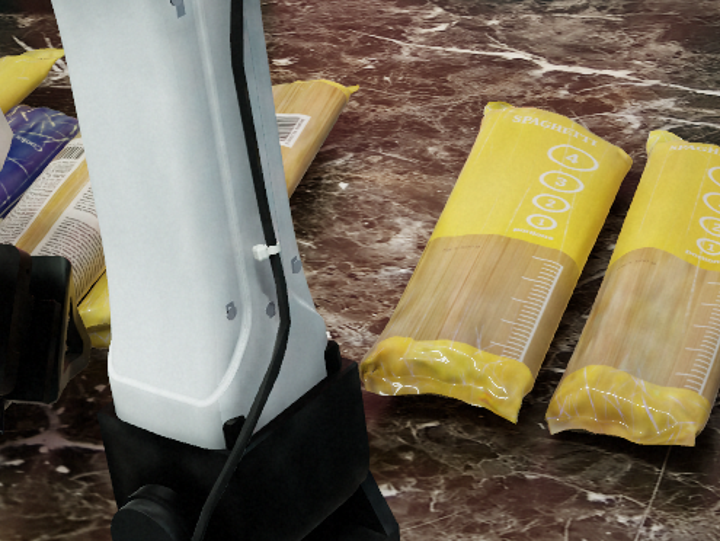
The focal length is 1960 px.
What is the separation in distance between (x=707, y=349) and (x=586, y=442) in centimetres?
7.1

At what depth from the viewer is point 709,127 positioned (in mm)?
1147

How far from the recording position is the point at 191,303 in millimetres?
619

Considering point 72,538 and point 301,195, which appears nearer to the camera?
point 72,538

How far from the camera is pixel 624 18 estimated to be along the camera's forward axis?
4.220 ft

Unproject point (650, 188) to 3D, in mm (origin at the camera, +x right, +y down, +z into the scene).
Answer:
(153, -43, 1030)

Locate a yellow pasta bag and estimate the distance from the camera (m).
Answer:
(485, 311), 0.916 m

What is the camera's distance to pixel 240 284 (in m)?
0.621

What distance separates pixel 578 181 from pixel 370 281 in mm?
123

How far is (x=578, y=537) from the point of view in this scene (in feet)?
2.713

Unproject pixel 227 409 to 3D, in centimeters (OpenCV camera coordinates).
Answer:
(-4.2, 4.4, 62.8)

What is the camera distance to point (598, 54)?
1.241 metres

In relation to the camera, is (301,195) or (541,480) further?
(301,195)

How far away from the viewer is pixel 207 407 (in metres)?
0.627

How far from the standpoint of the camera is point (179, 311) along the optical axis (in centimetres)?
62.3

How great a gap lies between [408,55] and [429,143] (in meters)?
0.124

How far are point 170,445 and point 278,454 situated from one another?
3.6 centimetres

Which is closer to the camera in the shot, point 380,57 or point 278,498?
point 278,498
